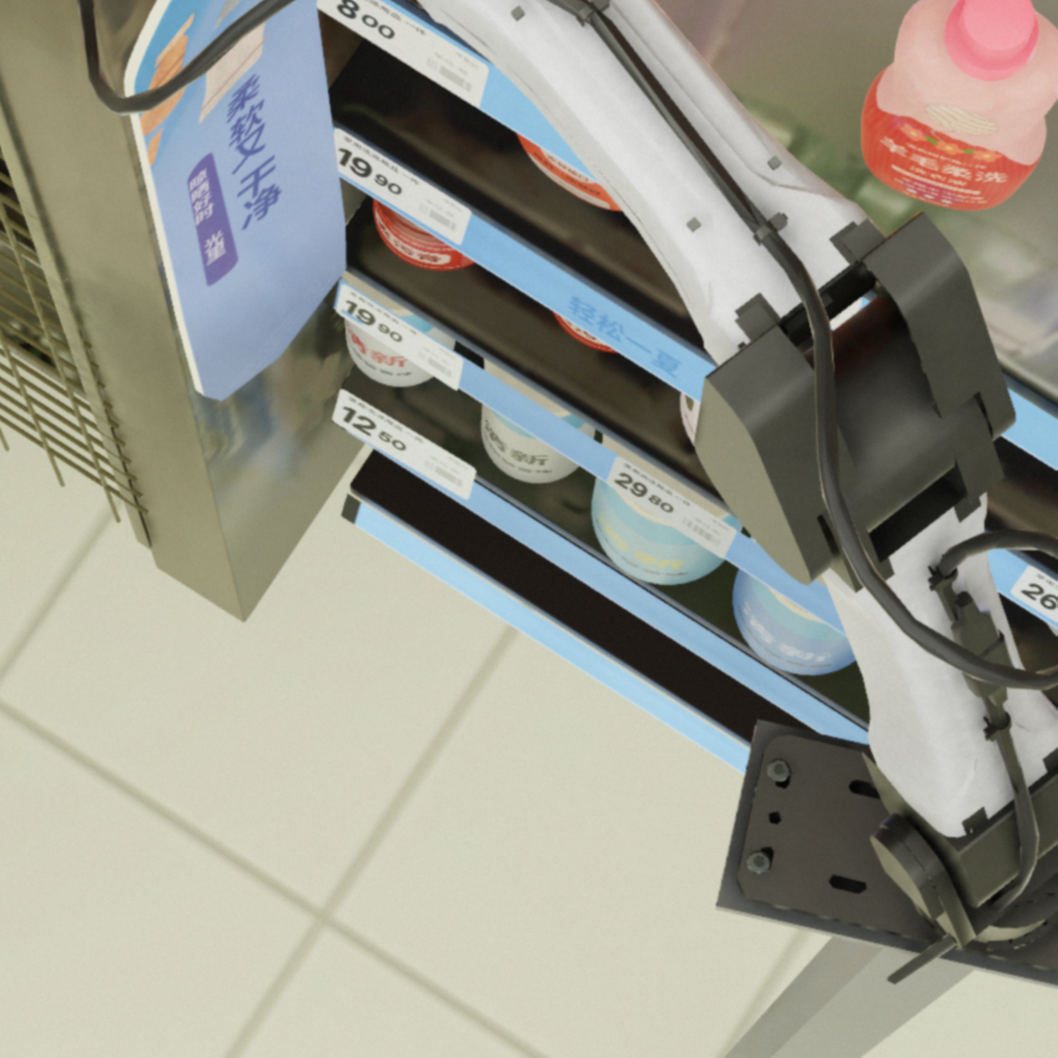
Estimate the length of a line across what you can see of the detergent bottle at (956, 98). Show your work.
Physical span: about 7.2 cm
Opposite edges: (878, 74), (1045, 127)
Span in the image = sqrt((1045 - 878)^2 + (127 - 74)^2) = 175 px
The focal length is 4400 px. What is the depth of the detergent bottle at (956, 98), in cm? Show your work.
Distance = focal length * physical span / span in the image = 4400 * 7.2 / 175 = 181.0 cm
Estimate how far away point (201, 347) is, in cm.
213.3
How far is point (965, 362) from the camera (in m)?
1.454
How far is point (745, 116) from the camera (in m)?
1.439
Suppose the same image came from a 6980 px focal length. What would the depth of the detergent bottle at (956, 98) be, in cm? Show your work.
Distance = focal length * physical span / span in the image = 6980 * 7.2 / 175 = 287.2 cm
